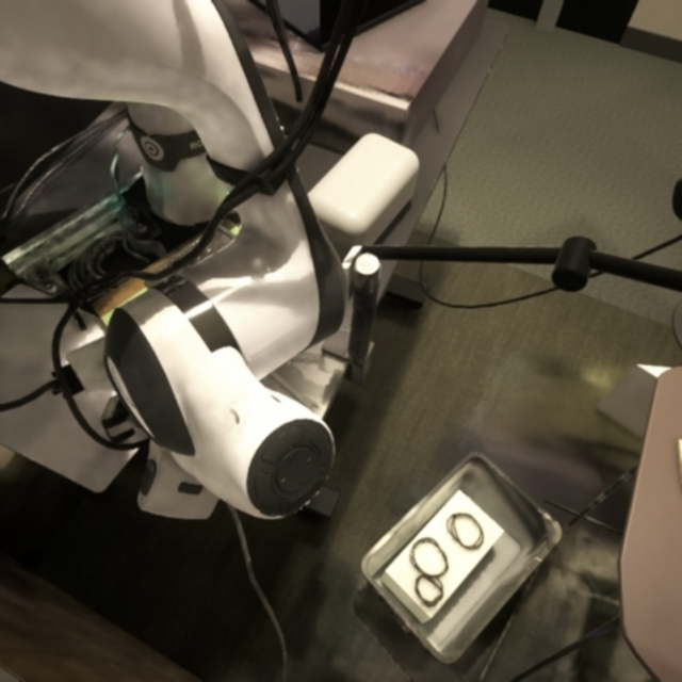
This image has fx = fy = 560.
object length the white rectangular slab near (444, 571) (cm) = 28.6
nearer item, the grey cable coil vs the white rectangular slab near (444, 571) = grey cable coil
